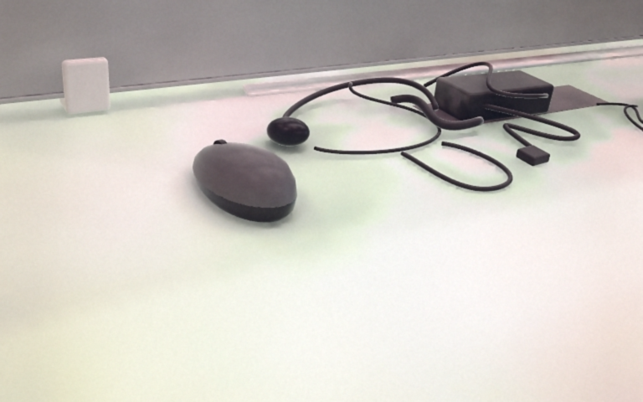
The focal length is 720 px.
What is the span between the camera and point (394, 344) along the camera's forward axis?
0.416m

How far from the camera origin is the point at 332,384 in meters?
0.382

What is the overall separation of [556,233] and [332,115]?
0.862 ft

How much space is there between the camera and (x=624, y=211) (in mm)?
592

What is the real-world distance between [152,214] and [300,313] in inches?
5.92

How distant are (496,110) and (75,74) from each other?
40.7 centimetres

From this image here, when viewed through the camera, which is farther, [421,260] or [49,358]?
[421,260]

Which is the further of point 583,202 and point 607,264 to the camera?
point 583,202

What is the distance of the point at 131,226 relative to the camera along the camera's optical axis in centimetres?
50.3

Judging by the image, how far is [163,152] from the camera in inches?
24.08

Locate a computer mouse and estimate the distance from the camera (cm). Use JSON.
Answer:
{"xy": [234, 182], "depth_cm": 51.4}

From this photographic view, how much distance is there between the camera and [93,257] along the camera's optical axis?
0.465 meters

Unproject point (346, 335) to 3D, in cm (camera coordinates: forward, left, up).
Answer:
(41.9, -1.4, -7.8)

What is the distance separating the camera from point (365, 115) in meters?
0.727

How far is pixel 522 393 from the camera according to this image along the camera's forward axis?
390 millimetres

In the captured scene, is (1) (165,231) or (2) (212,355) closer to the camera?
(2) (212,355)

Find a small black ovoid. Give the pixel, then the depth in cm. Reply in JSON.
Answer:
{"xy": [287, 132], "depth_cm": 62.5}

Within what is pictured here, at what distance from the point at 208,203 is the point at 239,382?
0.192 meters

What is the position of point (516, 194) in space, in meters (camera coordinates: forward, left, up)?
(0.601, -0.163, 0.005)
